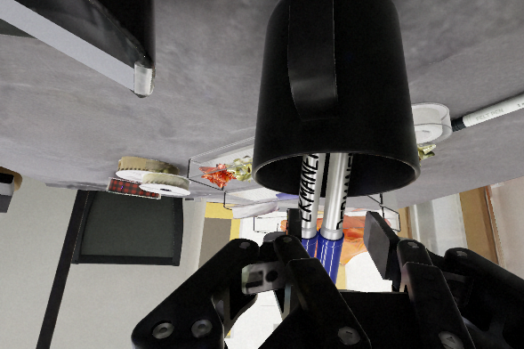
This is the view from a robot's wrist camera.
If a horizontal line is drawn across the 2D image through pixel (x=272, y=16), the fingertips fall below it.
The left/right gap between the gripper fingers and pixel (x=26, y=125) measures 0.355 meters to the left.
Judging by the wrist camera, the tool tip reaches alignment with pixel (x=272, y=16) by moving up.
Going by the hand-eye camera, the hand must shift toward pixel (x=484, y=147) up.
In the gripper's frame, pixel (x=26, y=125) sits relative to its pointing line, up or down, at 0.048 meters up.
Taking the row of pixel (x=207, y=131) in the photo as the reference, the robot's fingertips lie below it.
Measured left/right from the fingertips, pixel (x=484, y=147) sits 0.225 meters to the right.
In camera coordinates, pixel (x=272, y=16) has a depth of 0.147 meters.
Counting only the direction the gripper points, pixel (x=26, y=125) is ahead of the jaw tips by 0.180 meters.
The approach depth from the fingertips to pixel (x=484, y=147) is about 0.192 meters.
